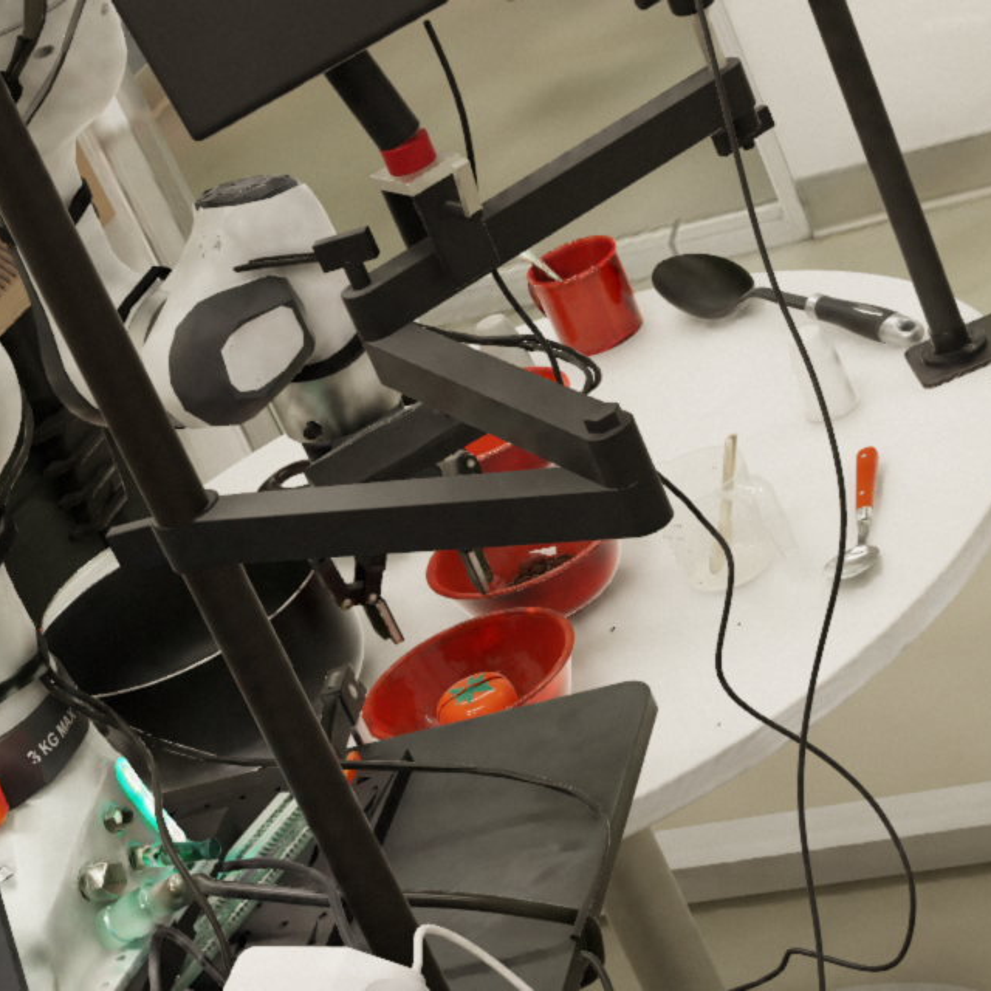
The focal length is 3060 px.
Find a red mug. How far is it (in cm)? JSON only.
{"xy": [593, 315], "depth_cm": 272.2}
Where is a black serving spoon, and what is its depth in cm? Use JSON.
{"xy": [728, 287], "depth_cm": 273.7}
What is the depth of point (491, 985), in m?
1.673
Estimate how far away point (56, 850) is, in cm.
170.7
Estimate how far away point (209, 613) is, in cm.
145.6
